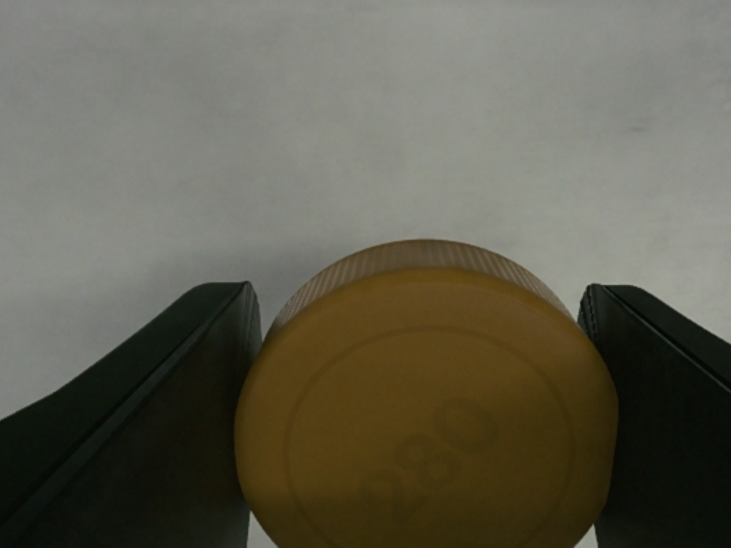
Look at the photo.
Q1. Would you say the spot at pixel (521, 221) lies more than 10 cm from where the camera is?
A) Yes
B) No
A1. A) Yes

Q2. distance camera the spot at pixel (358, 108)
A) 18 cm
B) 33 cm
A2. A) 18 cm

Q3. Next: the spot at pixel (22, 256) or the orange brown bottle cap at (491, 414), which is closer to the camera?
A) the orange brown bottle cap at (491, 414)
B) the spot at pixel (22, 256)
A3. A) the orange brown bottle cap at (491, 414)

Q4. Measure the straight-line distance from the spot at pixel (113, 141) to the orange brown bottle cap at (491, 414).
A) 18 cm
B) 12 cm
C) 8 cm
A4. A) 18 cm

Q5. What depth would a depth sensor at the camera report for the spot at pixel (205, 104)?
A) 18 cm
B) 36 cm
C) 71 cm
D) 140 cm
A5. A) 18 cm

